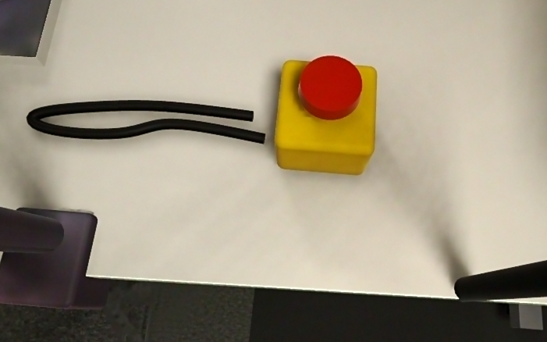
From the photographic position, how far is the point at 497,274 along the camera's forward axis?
9.66 inches

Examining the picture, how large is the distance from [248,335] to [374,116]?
2.754 ft

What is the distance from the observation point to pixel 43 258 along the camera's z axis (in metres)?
0.320

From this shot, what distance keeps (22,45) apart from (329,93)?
0.271m

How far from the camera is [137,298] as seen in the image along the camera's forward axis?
3.444 ft

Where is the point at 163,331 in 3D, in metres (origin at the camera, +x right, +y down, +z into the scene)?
(-0.257, 0.379, 1.023)

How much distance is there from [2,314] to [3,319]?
13 millimetres

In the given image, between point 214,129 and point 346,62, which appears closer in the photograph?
point 346,62

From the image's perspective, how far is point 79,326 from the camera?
1036 millimetres

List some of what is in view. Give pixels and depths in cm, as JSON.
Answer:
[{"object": "stop button box", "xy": [314, 130], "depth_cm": 29.5}]

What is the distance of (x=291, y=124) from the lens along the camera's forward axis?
0.974 feet

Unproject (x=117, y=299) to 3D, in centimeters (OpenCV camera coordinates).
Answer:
(-37.3, 30.9, 105.2)

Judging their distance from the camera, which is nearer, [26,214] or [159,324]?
[26,214]

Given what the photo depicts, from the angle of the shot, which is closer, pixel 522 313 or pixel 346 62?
pixel 346 62

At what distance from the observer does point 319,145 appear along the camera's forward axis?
292 millimetres

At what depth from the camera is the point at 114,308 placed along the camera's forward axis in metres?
1.046

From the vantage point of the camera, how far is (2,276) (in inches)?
12.51

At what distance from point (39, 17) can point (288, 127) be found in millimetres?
248
